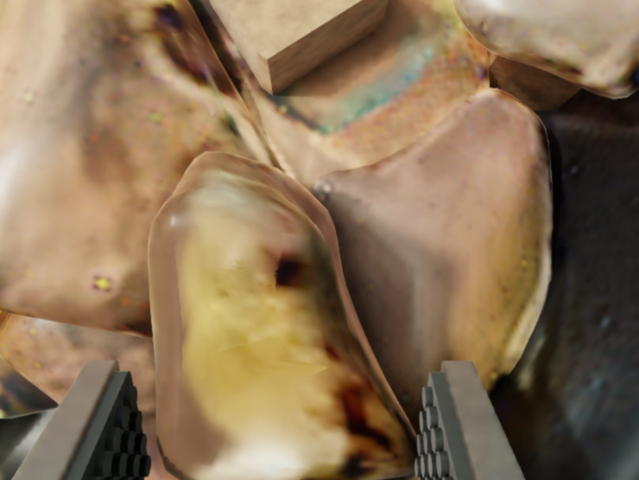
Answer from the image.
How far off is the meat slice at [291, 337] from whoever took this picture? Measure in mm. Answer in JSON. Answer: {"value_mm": 75}
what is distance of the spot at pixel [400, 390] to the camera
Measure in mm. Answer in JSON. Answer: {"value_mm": 111}
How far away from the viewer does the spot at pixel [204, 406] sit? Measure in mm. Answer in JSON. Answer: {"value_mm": 75}
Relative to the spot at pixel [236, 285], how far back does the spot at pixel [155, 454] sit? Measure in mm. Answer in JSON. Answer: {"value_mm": 45}
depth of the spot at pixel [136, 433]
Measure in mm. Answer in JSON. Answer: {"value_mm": 88}
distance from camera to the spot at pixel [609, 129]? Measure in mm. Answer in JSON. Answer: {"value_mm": 122}
